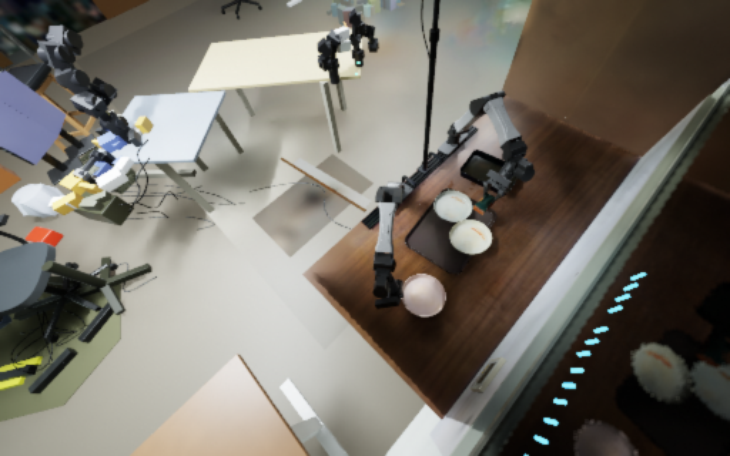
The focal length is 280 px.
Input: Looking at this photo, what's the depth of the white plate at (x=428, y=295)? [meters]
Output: 1.20 meters.
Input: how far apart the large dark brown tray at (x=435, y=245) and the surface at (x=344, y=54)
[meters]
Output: 1.75 meters.
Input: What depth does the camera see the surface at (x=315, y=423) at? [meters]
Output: 1.54 meters.
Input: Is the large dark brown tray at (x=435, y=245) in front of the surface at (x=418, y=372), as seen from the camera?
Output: Nope.
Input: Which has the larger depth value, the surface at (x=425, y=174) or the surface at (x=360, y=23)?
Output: The surface at (x=360, y=23).
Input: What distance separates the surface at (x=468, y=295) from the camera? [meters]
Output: 1.20 meters.
